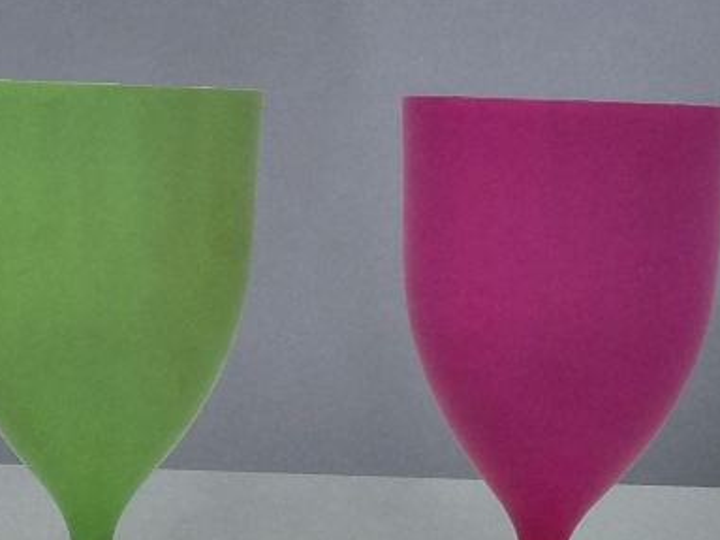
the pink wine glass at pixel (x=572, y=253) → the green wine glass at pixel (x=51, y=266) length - 11.8 centimetres
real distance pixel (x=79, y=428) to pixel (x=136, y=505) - 24.5 centimetres
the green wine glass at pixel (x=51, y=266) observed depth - 31.7 centimetres
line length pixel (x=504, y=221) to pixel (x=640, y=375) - 4.9 centimetres
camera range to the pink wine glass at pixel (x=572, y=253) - 32.1 centimetres
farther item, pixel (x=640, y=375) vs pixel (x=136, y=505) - Pixel (x=136, y=505)
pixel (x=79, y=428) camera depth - 33.3 centimetres
